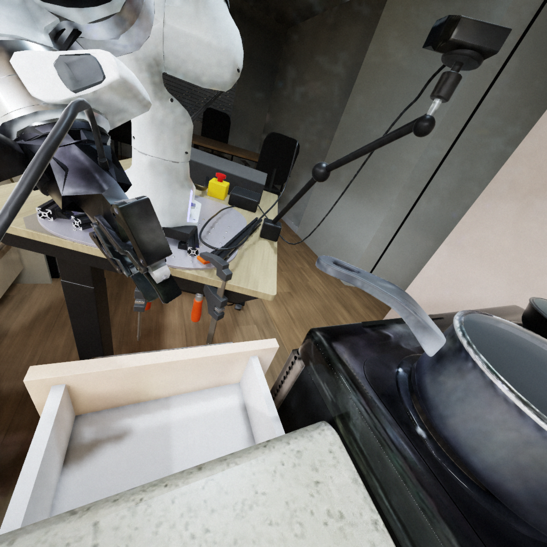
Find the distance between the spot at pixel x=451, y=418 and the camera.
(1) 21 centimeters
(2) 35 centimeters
(1)
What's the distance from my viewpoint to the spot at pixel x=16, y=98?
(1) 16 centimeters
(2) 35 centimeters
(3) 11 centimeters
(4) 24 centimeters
(1)
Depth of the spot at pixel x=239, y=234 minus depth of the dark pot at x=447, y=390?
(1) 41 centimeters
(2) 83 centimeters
(1)
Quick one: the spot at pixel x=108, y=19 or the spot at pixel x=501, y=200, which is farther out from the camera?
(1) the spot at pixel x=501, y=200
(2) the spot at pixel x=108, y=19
(1)
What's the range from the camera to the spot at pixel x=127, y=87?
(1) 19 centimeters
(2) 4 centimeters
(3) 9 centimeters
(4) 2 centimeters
(1)
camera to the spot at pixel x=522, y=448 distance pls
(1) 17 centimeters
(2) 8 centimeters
(1)
